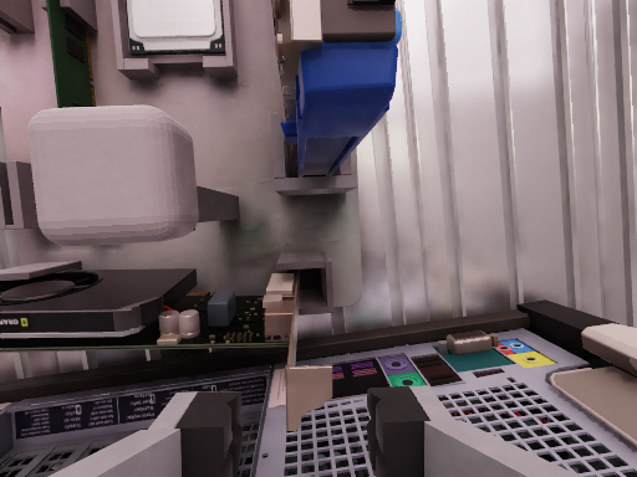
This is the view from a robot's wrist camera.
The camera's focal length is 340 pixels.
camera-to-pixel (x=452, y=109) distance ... 0.213 m
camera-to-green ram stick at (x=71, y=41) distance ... 0.176 m
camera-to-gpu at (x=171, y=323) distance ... 0.142 m
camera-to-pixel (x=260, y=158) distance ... 0.204 m
